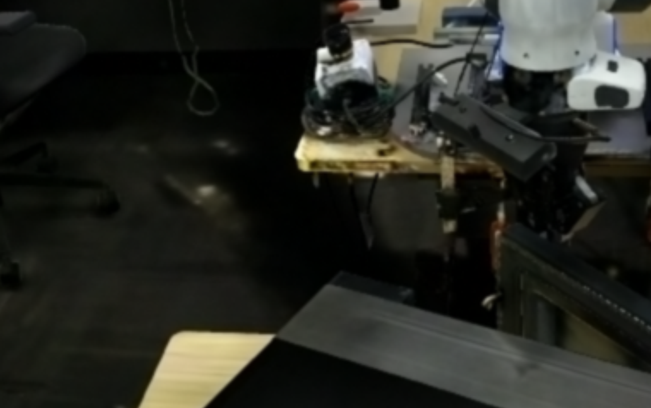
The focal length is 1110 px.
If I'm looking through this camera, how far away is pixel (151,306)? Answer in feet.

Roughly 8.8 ft

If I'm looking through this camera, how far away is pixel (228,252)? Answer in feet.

Roughly 9.4 ft

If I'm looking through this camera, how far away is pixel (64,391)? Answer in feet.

Roughly 8.0 ft

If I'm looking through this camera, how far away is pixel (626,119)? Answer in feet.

Roughly 4.9 ft

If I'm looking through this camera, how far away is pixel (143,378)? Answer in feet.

Roughly 8.1 ft

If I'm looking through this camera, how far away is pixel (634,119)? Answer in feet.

Roughly 4.9 ft

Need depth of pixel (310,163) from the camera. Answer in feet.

Roughly 4.9 ft

